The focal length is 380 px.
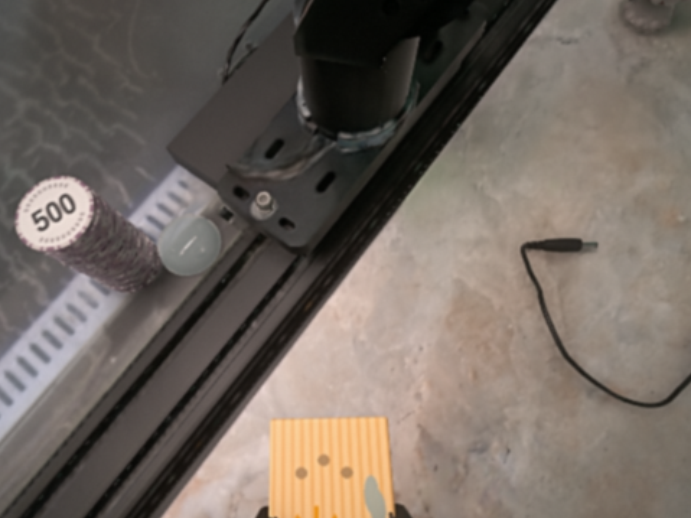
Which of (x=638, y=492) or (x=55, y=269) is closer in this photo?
(x=638, y=492)

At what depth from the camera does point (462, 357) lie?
0.225 metres

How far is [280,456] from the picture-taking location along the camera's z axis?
83mm

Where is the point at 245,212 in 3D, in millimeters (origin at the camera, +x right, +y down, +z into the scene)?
(-60, -24, 227)

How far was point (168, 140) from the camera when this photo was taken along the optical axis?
0.910ft

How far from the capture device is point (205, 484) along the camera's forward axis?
194 millimetres

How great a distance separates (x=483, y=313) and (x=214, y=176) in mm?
187

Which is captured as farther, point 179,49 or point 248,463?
point 179,49

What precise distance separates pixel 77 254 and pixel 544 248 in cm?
25.8

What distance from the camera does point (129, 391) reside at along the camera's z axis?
212mm

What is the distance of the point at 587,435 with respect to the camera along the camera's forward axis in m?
0.210

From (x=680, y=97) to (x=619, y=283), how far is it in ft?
0.458

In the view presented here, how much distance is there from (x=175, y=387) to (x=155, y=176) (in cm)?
14.6

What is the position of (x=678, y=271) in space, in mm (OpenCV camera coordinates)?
(191, 12, 247)

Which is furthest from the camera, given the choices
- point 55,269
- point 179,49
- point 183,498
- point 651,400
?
point 179,49

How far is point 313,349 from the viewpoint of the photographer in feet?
0.737

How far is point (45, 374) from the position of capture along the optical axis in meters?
0.212

